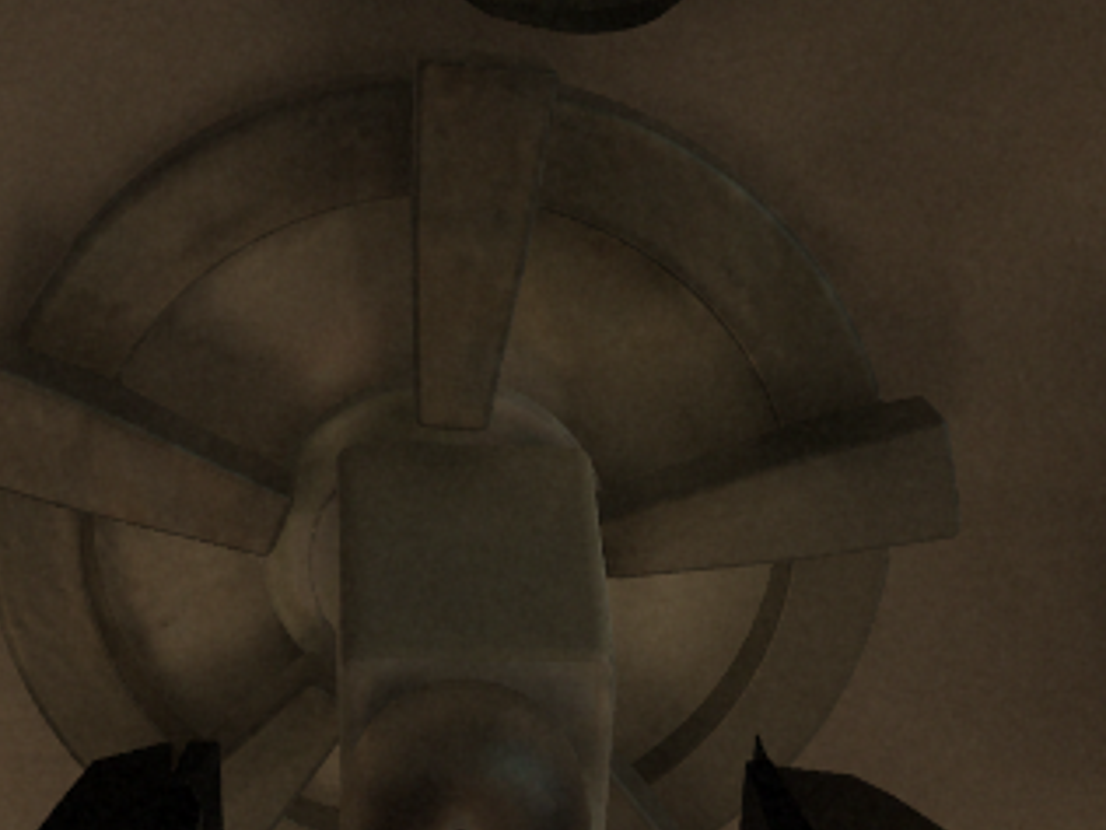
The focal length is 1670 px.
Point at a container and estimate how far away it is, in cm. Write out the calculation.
Position in the image: (484, 590)
Edges: (336, 674), (615, 674)
Size in the image = 615 - 336 = 279 px
Actual size ~ 3.0 cm
Distance = focal length * actual size / size in the image = 1670 * 3.0 / 279 = 18.0 cm
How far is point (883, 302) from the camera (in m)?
0.23
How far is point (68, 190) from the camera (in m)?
0.23
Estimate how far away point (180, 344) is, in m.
0.23
